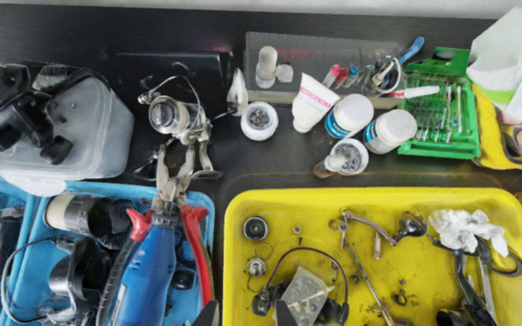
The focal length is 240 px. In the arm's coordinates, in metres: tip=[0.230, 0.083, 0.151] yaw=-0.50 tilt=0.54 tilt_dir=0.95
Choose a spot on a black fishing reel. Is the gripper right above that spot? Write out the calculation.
Black fishing reel: pixel (28, 121)
Going straight down, the gripper lands at: (244, 249)
Error right in the image ≈ -0.194 m
Error up in the image ≈ 0.124 m
Image right, in the arm's axes = (cos(yaw), sin(yaw)) = (cos(-0.50), sin(-0.50)) = (0.878, -0.479)
Image up, in the arm's axes = (-sin(yaw), cos(yaw)) = (0.479, 0.878)
Move = error right * image right + error up * image up = -0.194 * (0.878, -0.479) + 0.124 * (0.479, 0.878) = (-0.111, 0.202) m
Target = tip + move = (0.230, 0.083) + (-0.111, 0.202) = (0.119, 0.285) m
Distance to move = sqrt((-0.111)^2 + 0.202^2) = 0.230 m
Lined up (within 0.02 m)? 0.230 >= 0.02, so no
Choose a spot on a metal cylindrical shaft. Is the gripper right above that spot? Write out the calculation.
Metal cylindrical shaft: pixel (376, 238)
Going straight down, the gripper lands at: (244, 249)
Error right in the image ≈ 0.170 m
Error up in the image ≈ 0.013 m
Image right, in the arm's axes = (cos(yaw), sin(yaw)) = (cos(-0.50), sin(-0.50)) = (0.878, -0.479)
Image up, in the arm's axes = (-sin(yaw), cos(yaw)) = (0.479, 0.878)
Move = error right * image right + error up * image up = 0.170 * (0.878, -0.479) + 0.013 * (0.479, 0.878) = (0.155, -0.070) m
Target = tip + move = (0.230, 0.083) + (0.155, -0.070) = (0.385, 0.013) m
Distance to move = sqrt(0.155^2 + (-0.070)^2) = 0.170 m
Lined up (within 0.02 m)? 0.170 >= 0.02, so no
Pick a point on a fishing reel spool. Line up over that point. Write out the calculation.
Fishing reel spool: pixel (67, 214)
Going straight down, the gripper lands at: (244, 249)
Error right in the image ≈ -0.183 m
Error up in the image ≈ 0.043 m
Image right, in the arm's axes = (cos(yaw), sin(yaw)) = (cos(-0.50), sin(-0.50)) = (0.878, -0.479)
Image up, in the arm's axes = (-sin(yaw), cos(yaw)) = (0.479, 0.878)
Move = error right * image right + error up * image up = -0.183 * (0.878, -0.479) + 0.043 * (0.479, 0.878) = (-0.140, 0.125) m
Target = tip + move = (0.230, 0.083) + (-0.140, 0.125) = (0.090, 0.208) m
Distance to move = sqrt((-0.140)^2 + 0.125^2) = 0.188 m
Lined up already (within 0.02 m)? 0.188 >= 0.02, so no
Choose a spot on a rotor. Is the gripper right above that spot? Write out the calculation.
Rotor: pixel (84, 291)
Going straight down, the gripper lands at: (244, 249)
Error right in the image ≈ -0.165 m
Error up in the image ≈ -0.034 m
Image right, in the arm's axes = (cos(yaw), sin(yaw)) = (cos(-0.50), sin(-0.50)) = (0.878, -0.479)
Image up, in the arm's axes = (-sin(yaw), cos(yaw)) = (0.479, 0.878)
Move = error right * image right + error up * image up = -0.165 * (0.878, -0.479) + (-0.034) * (0.479, 0.878) = (-0.161, 0.049) m
Target = tip + move = (0.230, 0.083) + (-0.161, 0.049) = (0.069, 0.132) m
Distance to move = sqrt((-0.161)^2 + 0.049^2) = 0.168 m
Lined up (within 0.02 m)? 0.168 >= 0.02, so no
